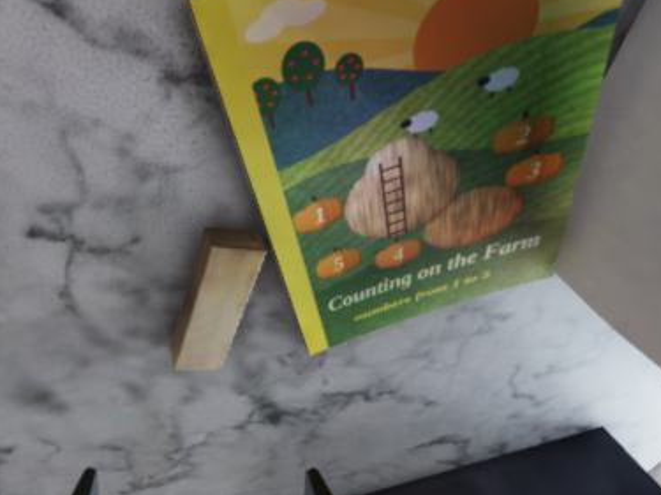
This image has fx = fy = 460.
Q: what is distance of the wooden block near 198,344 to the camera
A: 210mm
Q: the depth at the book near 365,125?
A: 179mm
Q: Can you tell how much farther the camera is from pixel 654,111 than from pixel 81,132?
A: 76mm
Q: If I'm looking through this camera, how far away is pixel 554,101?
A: 198mm
